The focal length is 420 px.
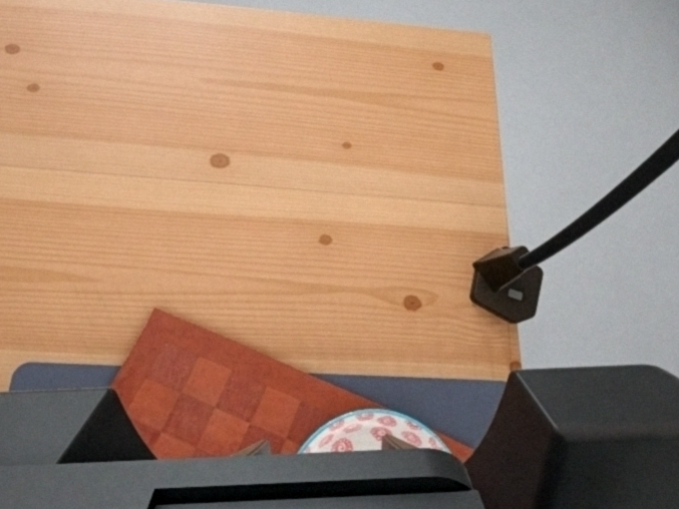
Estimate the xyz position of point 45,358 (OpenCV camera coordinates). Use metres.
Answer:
(-0.226, 0.080, 0.318)

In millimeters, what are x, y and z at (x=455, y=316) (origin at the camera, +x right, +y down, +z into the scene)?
(100, 53, 367)

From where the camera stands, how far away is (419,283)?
371mm

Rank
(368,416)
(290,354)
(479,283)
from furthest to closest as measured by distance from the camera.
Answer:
(479,283), (290,354), (368,416)

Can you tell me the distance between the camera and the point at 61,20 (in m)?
0.40

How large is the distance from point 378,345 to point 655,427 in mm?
313

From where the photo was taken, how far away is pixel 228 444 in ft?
1.03

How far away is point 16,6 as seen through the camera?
396mm

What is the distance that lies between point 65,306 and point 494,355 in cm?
35.4

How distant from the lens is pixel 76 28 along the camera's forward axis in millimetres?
398

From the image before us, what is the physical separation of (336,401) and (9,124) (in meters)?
0.37

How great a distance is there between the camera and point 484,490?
0.208 ft

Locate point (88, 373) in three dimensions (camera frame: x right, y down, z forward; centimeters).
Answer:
(-19.2, 9.1, 31.8)

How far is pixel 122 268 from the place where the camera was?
0.34 m

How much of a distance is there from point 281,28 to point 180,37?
102mm

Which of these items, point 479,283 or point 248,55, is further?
point 248,55

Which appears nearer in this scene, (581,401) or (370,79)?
(581,401)

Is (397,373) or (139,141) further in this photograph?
(139,141)

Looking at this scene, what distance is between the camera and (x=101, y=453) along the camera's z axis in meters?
0.05

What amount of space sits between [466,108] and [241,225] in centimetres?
25.5

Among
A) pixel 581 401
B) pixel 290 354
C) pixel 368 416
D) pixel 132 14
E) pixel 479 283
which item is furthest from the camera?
pixel 132 14

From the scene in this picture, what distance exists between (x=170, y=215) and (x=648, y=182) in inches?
13.33

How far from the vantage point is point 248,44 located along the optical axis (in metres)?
0.42
